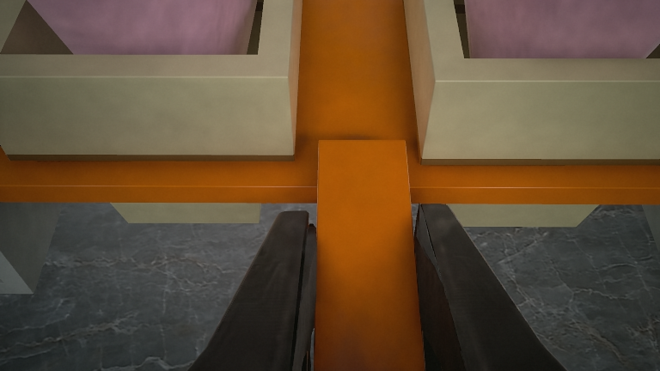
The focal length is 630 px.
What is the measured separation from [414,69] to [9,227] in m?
0.09

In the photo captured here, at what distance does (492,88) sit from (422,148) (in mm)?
17

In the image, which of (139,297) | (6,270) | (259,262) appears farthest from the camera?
(139,297)

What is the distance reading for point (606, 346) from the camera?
310mm

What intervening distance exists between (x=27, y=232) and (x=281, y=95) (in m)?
0.08

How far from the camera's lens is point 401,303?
0.08 meters

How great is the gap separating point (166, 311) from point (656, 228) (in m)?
0.23

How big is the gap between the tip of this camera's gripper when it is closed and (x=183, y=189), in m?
0.03

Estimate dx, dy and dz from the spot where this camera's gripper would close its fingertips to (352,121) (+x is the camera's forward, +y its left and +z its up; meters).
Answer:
(0.015, 0.001, 0.022)

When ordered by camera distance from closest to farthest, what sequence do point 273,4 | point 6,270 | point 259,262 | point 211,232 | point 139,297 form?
point 259,262
point 273,4
point 6,270
point 139,297
point 211,232

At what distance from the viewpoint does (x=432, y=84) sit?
9.6 centimetres

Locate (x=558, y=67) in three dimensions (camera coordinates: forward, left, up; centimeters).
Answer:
(9.6, -3.5, 1.8)

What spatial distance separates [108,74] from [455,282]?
5.9cm

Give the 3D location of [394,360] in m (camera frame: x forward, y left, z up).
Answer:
(0.079, -0.008, -0.022)

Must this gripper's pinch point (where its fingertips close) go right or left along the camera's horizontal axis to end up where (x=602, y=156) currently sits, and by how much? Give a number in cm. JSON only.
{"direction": "right", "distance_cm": 4.1}

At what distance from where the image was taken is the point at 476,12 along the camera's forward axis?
0.339ft

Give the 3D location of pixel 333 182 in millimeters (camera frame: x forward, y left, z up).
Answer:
(96, 0, 0)

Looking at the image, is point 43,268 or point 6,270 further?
point 43,268

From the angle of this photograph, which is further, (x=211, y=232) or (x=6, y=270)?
(x=211, y=232)

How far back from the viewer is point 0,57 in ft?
0.32

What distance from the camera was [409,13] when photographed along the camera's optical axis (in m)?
0.12

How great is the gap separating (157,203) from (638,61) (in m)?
0.10

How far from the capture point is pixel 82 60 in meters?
0.10

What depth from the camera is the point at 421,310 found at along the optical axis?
0.08 metres

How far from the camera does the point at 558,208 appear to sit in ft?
0.44

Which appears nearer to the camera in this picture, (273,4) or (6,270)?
(273,4)

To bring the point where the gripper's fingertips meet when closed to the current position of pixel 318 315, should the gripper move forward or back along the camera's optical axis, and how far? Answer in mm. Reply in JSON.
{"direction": "back", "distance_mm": 18}
